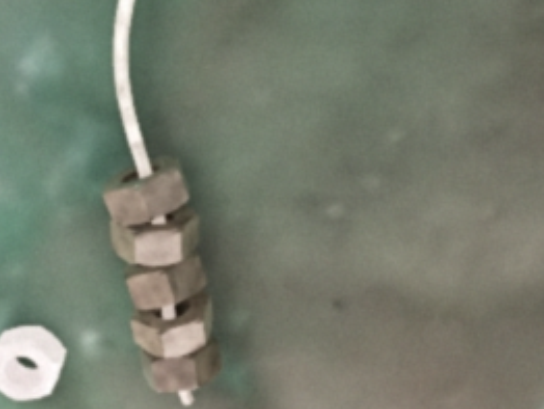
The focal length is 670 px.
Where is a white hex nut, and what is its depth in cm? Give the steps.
Location: (13, 383)
Endpoints: (13, 398), (38, 326)
Size in the image = sqrt((38 - 13)^2 + (398 - 326)^2) = 76 px
True size ≈ 1.5 cm
Distance from the camera = focal length * true size / size in the image = 670 * 1.5 / 76 = 13.2 cm
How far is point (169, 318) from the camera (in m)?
0.127
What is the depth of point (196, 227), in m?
0.121
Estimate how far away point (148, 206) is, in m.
0.111
